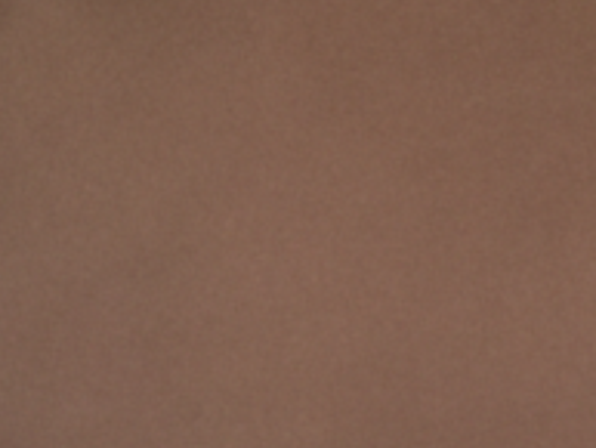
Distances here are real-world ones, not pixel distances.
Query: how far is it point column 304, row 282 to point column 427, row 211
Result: Around 70 mm.
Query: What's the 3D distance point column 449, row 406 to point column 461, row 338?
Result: Just about 33 mm.
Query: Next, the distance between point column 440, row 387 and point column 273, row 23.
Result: About 200 mm apart.
